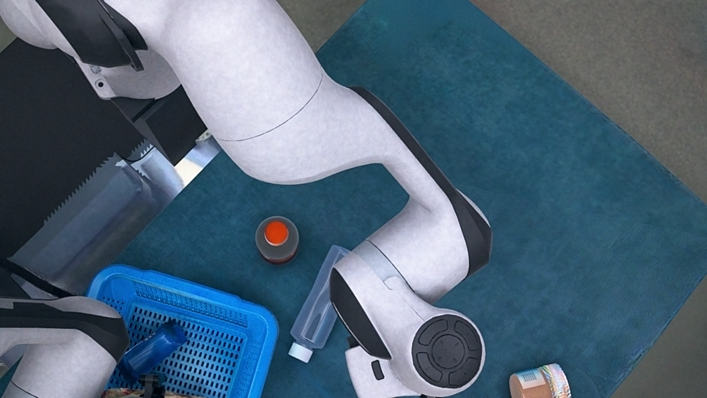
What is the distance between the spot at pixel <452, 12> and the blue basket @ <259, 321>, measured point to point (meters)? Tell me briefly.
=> Roughly 0.59 m in a straight line.
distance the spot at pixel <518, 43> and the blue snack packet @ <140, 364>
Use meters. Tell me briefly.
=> ~0.78 m
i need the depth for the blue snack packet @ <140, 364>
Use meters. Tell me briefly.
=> Approximately 1.22 m.
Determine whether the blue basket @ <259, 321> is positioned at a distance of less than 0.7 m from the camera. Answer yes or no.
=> no
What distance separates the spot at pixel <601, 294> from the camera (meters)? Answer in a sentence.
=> The spot at pixel <601, 294> sits about 1.33 m away.
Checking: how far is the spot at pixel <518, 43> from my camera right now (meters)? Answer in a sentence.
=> The depth is 1.39 m.
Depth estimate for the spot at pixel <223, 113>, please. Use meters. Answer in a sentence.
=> It's roughly 0.68 m from the lens.
